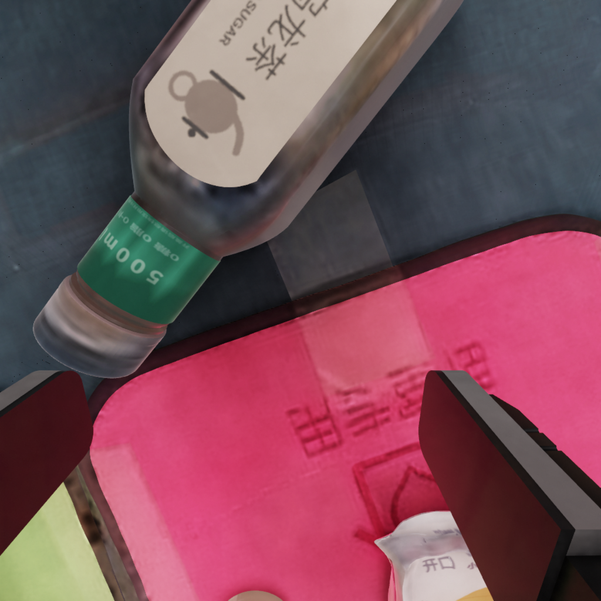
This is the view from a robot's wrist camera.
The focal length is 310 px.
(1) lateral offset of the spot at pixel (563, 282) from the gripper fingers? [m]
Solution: Taken left-right from the claw, the spot at pixel (563, 282) is located 0.135 m to the right.
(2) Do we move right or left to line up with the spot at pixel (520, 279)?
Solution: Relative to my fingers, the spot at pixel (520, 279) is on my right.
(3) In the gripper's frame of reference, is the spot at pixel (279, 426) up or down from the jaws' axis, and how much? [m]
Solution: The gripper's vertical error to the spot at pixel (279, 426), expressed in its own frame, is 0.058 m down.
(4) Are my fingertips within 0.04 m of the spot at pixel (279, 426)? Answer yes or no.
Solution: no
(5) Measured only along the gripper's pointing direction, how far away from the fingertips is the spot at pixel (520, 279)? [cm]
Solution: The gripper's remaining advance to be level with the spot at pixel (520, 279) is 7.7 cm.
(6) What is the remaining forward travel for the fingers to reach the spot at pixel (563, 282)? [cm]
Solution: The along-axis distance from the fingertips to the spot at pixel (563, 282) works out to 7.7 cm.
